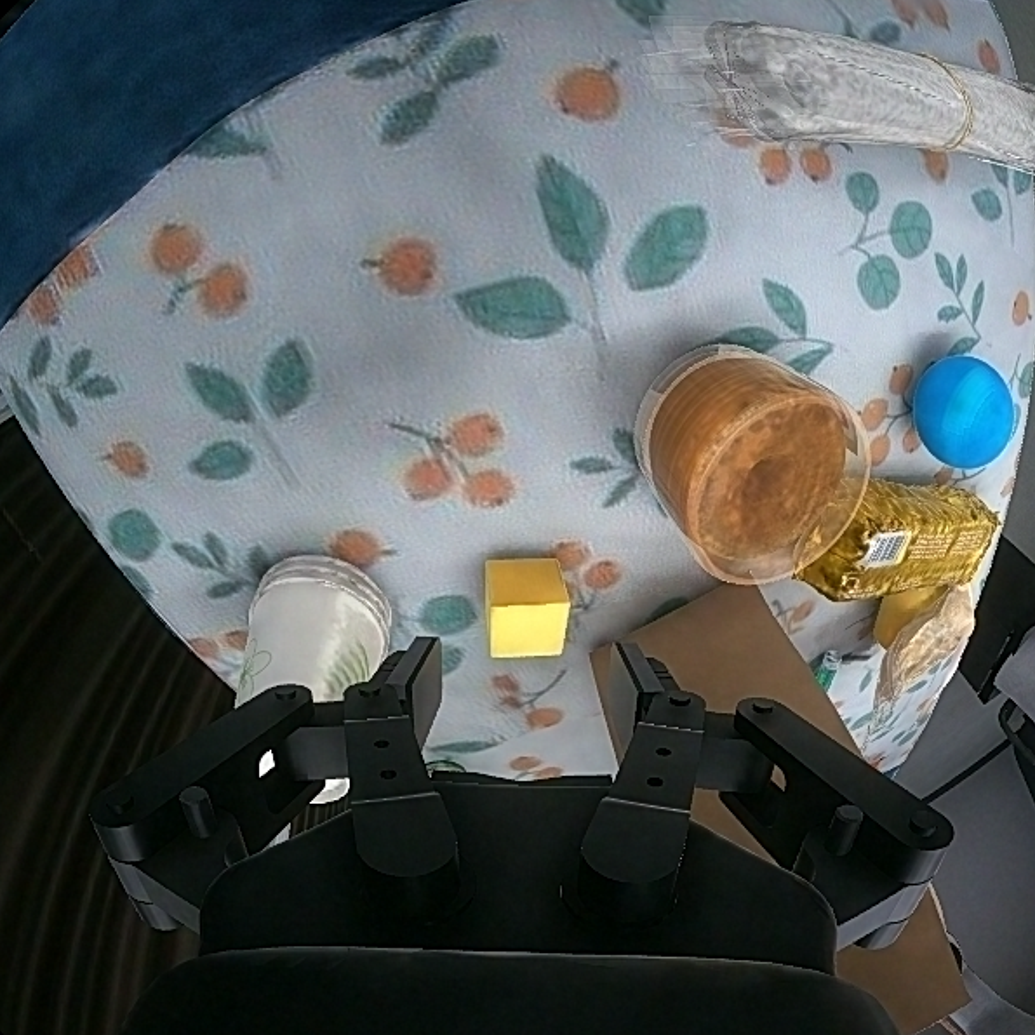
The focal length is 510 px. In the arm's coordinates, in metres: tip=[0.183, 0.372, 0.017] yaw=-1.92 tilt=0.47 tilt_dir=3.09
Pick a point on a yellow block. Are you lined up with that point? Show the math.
Yellow block: at (519, 618)
Where the gripper would land: (497, 498)
Error right in the picture ≈ 0.007 m
Error up in the picture ≈ -0.041 m
Picture right, in the arm's axes = (cos(yaw), sin(yaw)) = (cos(-1.92), sin(-1.92)) = (-0.342, -0.940)
Picture up, in the arm's axes = (-sin(yaw), cos(yaw)) = (0.940, -0.342)
Move = error right · picture right + error up · picture up = 0.007 · (-0.342, -0.940) + (-0.041) · (0.940, -0.342) = (-0.041, 0.007) m
Goal = tip + move = (0.183, 0.372) + (-0.041, 0.007) = (0.142, 0.379) m
Distance to move = √((-0.041)² + 0.007²) = 0.042 m
Lined up (within 0.02 m)? 0.042 ≥ 0.02, so no
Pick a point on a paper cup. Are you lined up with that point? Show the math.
Paper cup: at (315, 571)
Where the gripper would land: (497, 498)
Error right in the picture ≈ -0.089 m
Error up in the picture ≈ -0.028 m
Picture right, in the arm's axes = (cos(yaw), sin(yaw)) = (cos(-1.92), sin(-1.92)) = (-0.342, -0.940)
Picture up, in the arm's axes = (-sin(yaw), cos(yaw)) = (0.940, -0.342)
Move = error right · picture right + error up · picture up = -0.089 · (-0.342, -0.940) + (-0.028) · (0.940, -0.342) = (0.004, 0.093) m
Goal = tip + move = (0.183, 0.372) + (0.004, 0.093) = (0.187, 0.465) m
Distance to move = √(0.004² + 0.093²) = 0.093 m
Lined up (within 0.02 m)? 0.093 ≥ 0.02, so no
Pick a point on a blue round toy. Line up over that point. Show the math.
Blue round toy: at (964, 423)
Where the gripper would land: (497, 498)
Error right in the picture ≈ 0.223 m
Error up in the picture ≈ 0.064 m
Picture right, in the arm's axes = (cos(yaw), sin(yaw)) = (cos(-1.92), sin(-1.92)) = (-0.342, -0.940)
Picture up, in the arm's axes = (-sin(yaw), cos(yaw)) = (0.940, -0.342)
Move = error right · picture right + error up · picture up = 0.223 · (-0.342, -0.940) + 0.064 · (0.940, -0.342) = (-0.016, -0.232) m
Goal = tip + move = (0.183, 0.372) + (-0.016, -0.232) = (0.167, 0.140) m
Distance to move = √((-0.016)² + (-0.232)²) = 0.233 m
Lined up to begin with (within 0.02 m)? 0.233 ≥ 0.02, so no
